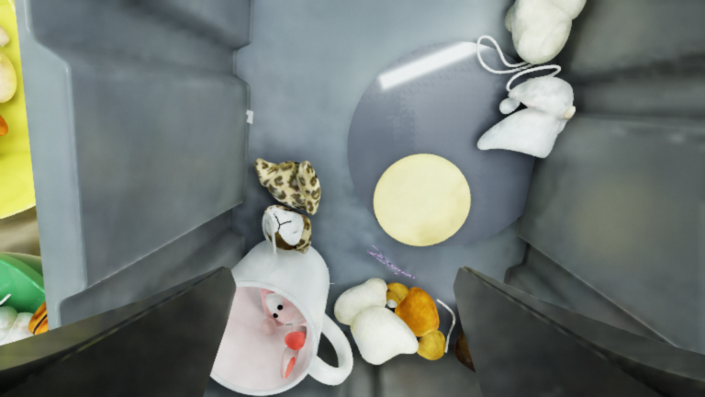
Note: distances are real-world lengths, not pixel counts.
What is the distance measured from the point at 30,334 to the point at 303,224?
0.270 m

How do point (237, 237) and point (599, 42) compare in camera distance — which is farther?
point (237, 237)

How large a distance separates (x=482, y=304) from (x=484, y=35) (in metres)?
0.212

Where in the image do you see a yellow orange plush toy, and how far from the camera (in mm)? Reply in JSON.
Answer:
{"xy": [422, 314], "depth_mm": 275}

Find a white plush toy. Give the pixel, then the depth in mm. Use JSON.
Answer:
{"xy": [379, 327], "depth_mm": 270}

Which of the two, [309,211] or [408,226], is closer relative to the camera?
[309,211]

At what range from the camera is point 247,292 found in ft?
0.994

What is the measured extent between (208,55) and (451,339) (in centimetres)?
28.4

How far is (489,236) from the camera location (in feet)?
0.950

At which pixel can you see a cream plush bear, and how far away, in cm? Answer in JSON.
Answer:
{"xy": [547, 39], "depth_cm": 22.6}

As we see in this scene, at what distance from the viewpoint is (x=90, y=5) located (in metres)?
0.141

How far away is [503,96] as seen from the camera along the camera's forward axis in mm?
263

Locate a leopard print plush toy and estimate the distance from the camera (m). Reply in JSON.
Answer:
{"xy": [293, 186], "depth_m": 0.261}

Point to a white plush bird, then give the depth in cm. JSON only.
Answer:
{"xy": [532, 124], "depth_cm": 23.6}

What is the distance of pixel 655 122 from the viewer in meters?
0.174

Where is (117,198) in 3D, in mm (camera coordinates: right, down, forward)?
(-97, 0, 152)

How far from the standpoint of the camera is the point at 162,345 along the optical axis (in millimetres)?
79

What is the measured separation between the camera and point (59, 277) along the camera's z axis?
0.459 feet

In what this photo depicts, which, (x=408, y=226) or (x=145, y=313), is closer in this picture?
(x=145, y=313)

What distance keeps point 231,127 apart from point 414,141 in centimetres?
13.1

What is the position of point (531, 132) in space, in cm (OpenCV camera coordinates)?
(11.6, -4.2, 23.8)

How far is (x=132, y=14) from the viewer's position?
163 millimetres
